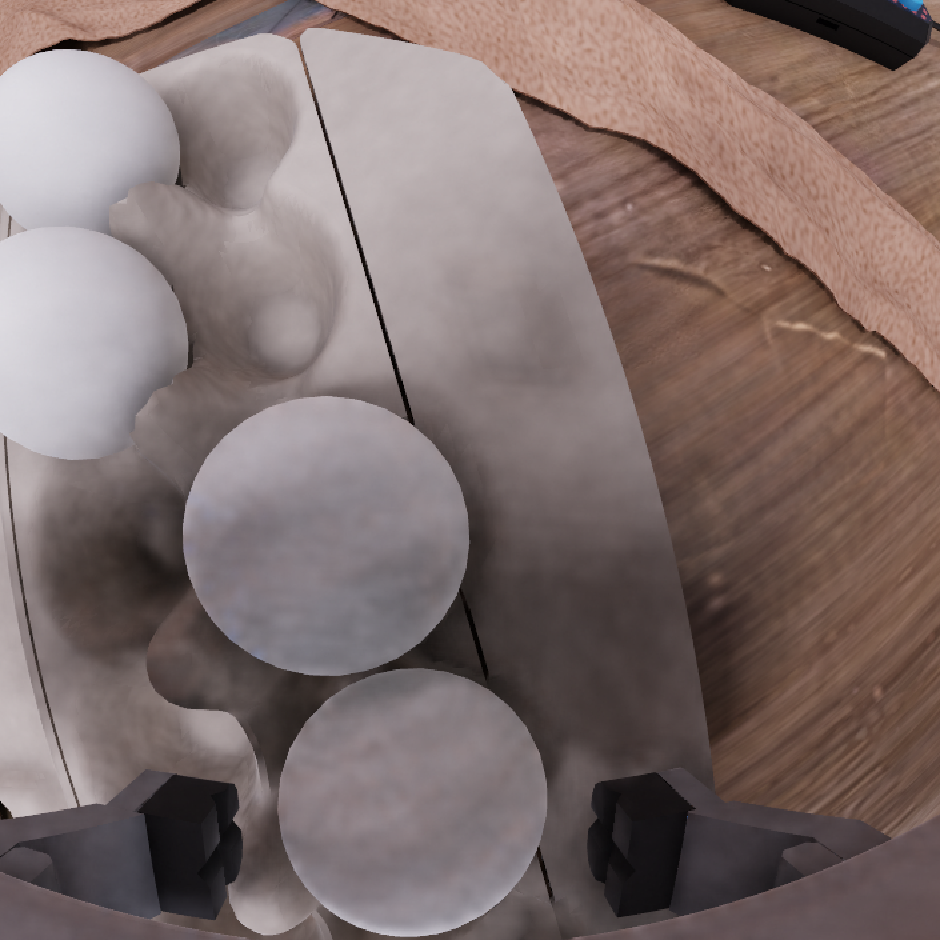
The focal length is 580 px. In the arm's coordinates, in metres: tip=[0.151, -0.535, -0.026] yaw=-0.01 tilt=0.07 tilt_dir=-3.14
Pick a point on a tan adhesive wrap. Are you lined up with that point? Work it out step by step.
Tan adhesive wrap: at (576, 62)
Going straight down, the gripper lands at: (423, 752)
Offset right in the picture ≈ 0.048 m
Offset up in the picture ≈ 0.185 m
Picture right, in the arm's axes = (cos(yaw), sin(yaw)) = (cos(-0.01), sin(-0.01)) = (1.000, -0.010)
Picture up, in the arm's axes = (-sin(yaw), cos(yaw)) = (0.010, 1.000)
Move = offset right * picture right + offset up * picture up = 0.048 * (1.000, -0.010) + 0.185 * (0.010, 1.000) = (0.050, 0.185) m
New position = tip + move = (0.151, -0.535) + (0.050, 0.185) = (0.201, -0.350) m
Length of the move = sqrt(0.050^2 + 0.185^2) = 0.192 m
Lined up (within 0.02 m)? 0.192 >= 0.02, so no
